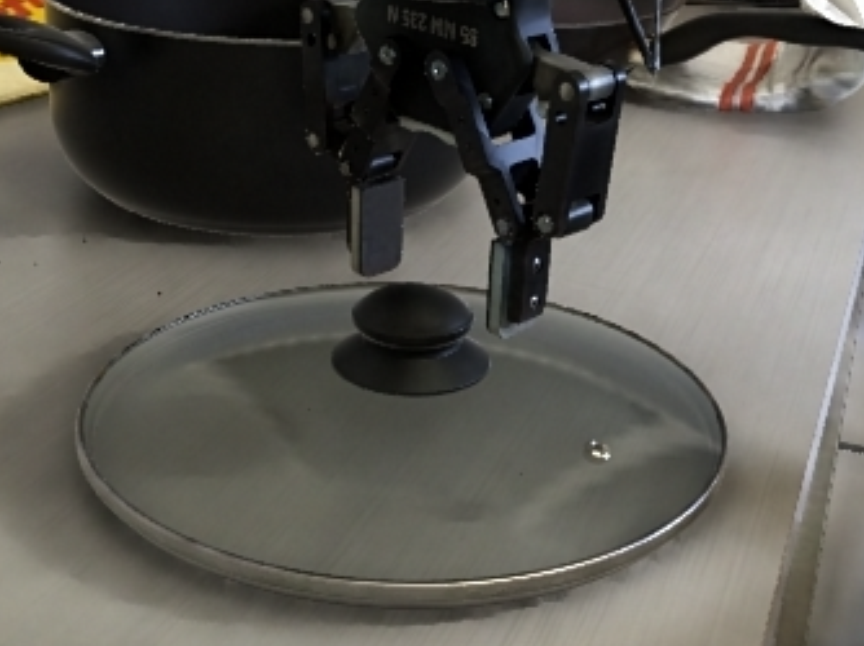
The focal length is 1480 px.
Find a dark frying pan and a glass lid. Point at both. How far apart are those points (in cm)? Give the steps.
Dark frying pan: at (689, 34), depth ≈ 101.5 cm
Glass lid: at (422, 450), depth ≈ 50.9 cm
Difference in the image plane ≈ 26.6 cm
Depth difference = 101.5 - 50.9 = 50.6 cm
Total distance = sqrt(difference in the image plane^2 + depth difference^2) = sqrt(26.6^2 + 50.6^2) = 57.2 cm
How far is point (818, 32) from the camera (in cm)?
95.8
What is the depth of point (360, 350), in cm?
55.3
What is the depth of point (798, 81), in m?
1.03
